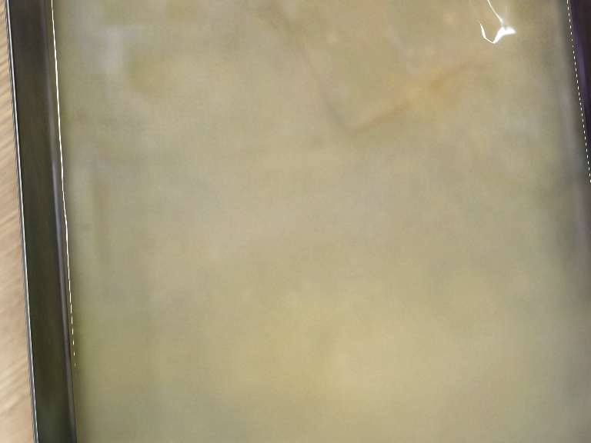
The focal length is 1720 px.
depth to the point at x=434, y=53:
553mm
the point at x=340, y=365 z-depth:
538mm
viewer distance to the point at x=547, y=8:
555mm
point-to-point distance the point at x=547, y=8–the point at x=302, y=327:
130mm
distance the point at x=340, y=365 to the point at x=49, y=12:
148mm
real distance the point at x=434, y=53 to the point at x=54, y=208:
131mm
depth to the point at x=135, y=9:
559mm
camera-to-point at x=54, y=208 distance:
540mm
